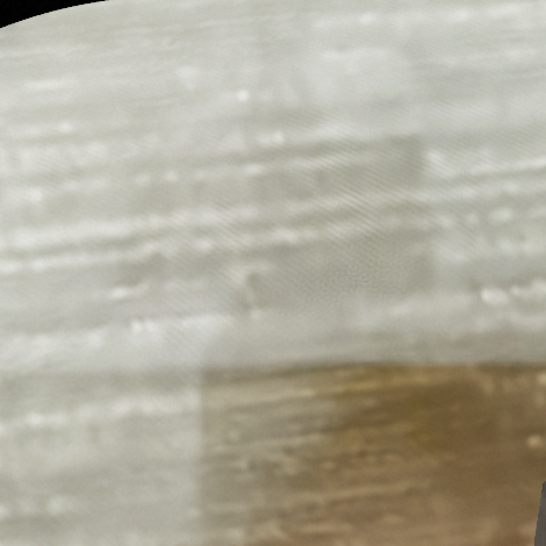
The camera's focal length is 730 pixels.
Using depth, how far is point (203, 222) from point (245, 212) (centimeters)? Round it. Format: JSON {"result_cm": 2}
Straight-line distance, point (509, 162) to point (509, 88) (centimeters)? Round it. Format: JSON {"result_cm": 5}
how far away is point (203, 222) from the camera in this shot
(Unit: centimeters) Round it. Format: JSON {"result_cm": 38}
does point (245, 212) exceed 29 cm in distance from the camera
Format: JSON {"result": true}
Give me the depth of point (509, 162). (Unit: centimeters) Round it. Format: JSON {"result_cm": 40}
